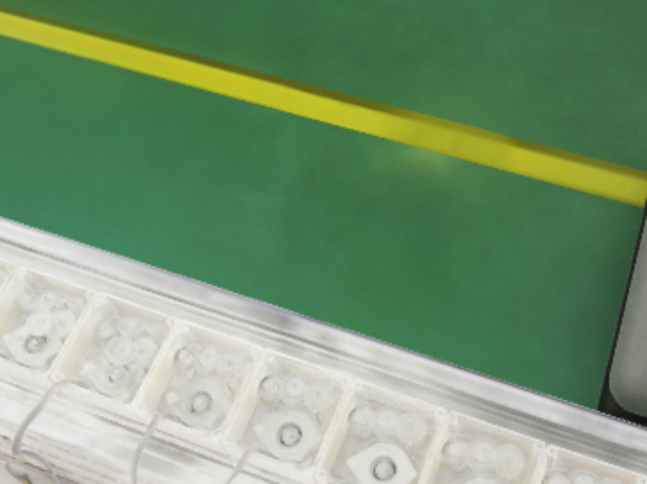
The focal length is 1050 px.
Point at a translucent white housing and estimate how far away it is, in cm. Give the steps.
Position in the image: (122, 325)
Edges: (94, 405), (130, 302)
Span in the image = √((130 − 94)² + (405 − 302)²) = 109 px
Actual span ≈ 5.6 cm
Distance = focal length × actual span / span in the image = 1050 × 5.6 / 109 = 53.9 cm
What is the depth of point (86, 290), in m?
0.570
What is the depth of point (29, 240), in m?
0.615
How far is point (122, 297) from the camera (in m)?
0.588
